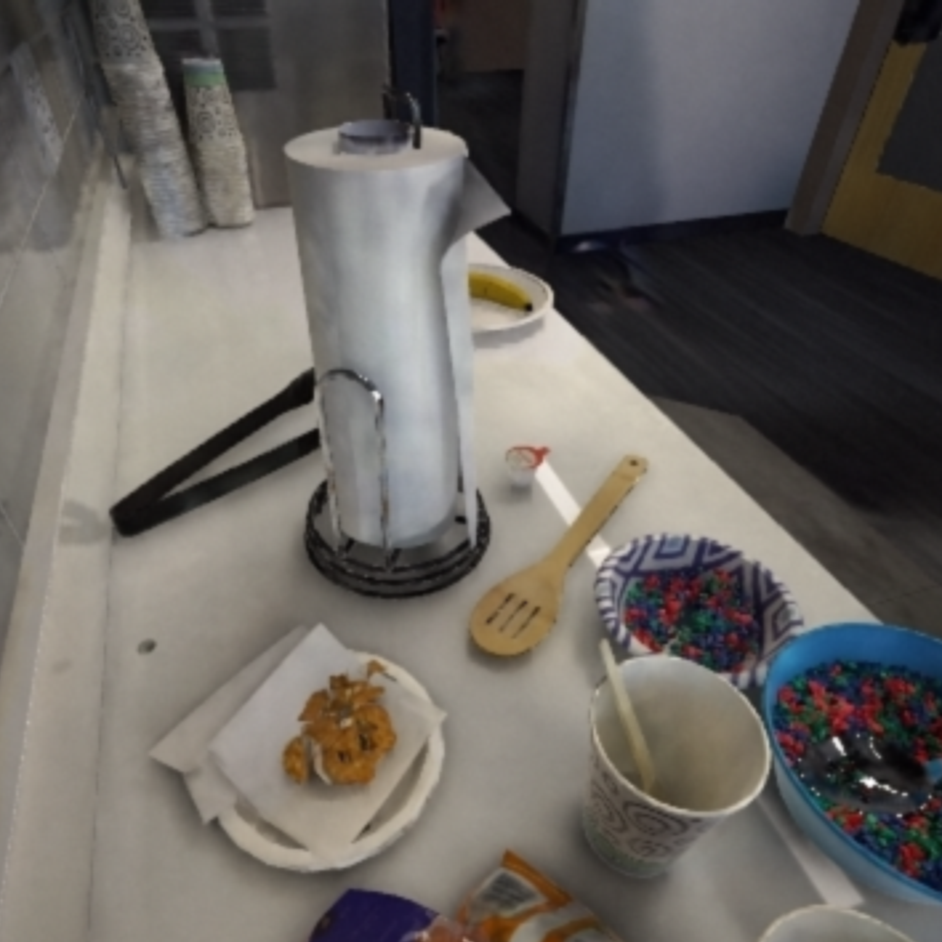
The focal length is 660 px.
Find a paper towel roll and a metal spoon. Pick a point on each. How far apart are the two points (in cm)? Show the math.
Paper towel roll: at (392, 304), depth ≈ 40.0 cm
Metal spoon: at (906, 781), depth ≈ 40.0 cm
Gap across the image ≈ 42.3 cm
Depth gap = 40.0 − 40.0 = 0.0 cm
Distance = √(gap across the image² + depth gap²) = √(42.3² + 0.0²) = 42.3 cm
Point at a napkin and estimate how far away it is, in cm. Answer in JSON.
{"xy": [246, 765], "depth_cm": 41.0}
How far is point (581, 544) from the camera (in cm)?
58.6
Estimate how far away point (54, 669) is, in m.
0.399
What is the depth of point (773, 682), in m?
0.421
